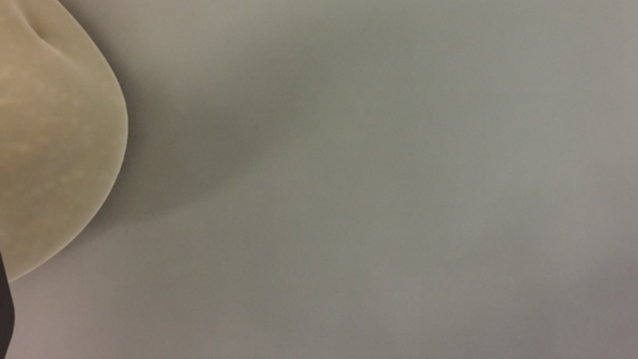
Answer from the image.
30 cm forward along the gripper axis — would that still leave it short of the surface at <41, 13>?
no

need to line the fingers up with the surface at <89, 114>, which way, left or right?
left

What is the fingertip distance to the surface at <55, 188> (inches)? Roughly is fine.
4 in

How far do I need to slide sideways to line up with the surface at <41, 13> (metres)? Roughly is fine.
left by 0.08 m

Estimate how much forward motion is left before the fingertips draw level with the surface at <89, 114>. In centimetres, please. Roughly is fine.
8 cm

